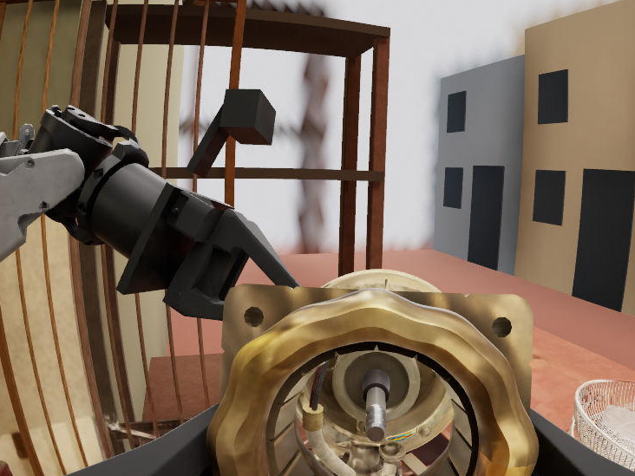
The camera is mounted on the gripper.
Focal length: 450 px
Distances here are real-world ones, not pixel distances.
distance from the spot at pixel (55, 198) to the spot at pixel (236, 332) is roughly 22.9 cm
The spot at pixel (109, 291) has a depth from the camera of 136.1 cm.
Looking through the camera, the white wire fan guard seen at (624, 450) is about 38.1 cm away.
In this image, the depth of the spot at pixel (55, 198) is roughly 26.1 cm.
Between the spot at pixel (236, 332) and the spot at pixel (185, 172), the lens is nearest to the spot at pixel (236, 332).
In camera coordinates, the spot at pixel (176, 458) has a depth of 7.5 cm.
The Euclidean distance from the spot at pixel (484, 375) to the white wire fan guard seen at (624, 450) measures 49.1 cm.
The picture puts the spot at pixel (39, 35) at a depth of 94.1 cm.
